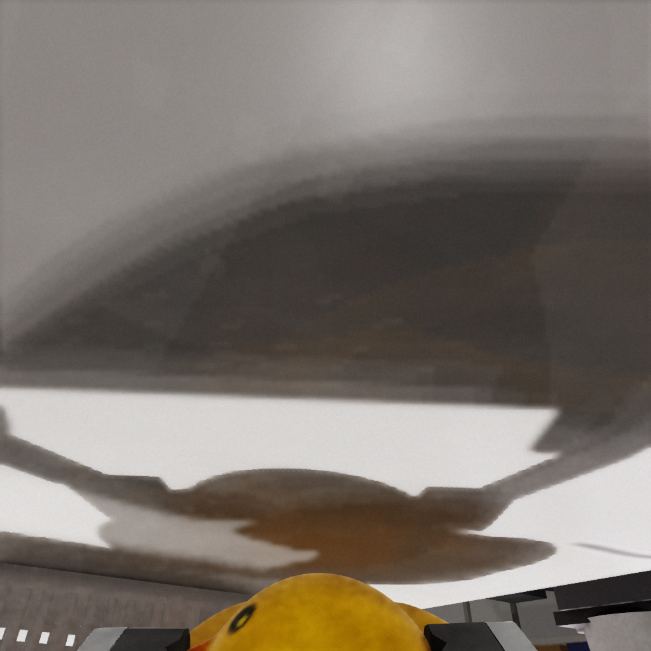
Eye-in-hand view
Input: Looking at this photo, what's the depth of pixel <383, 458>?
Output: About 6.2 centimeters.
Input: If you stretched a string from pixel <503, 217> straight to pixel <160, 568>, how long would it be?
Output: roughly 12.5 centimeters
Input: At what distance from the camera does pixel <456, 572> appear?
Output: Around 11.6 centimeters.
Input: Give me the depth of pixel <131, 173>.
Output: It's roughly 2.9 centimeters from the lens.
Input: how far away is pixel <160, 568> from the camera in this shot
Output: That's 12.0 centimeters.
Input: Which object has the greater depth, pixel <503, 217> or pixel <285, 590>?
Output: Pixel <285, 590> is farther.
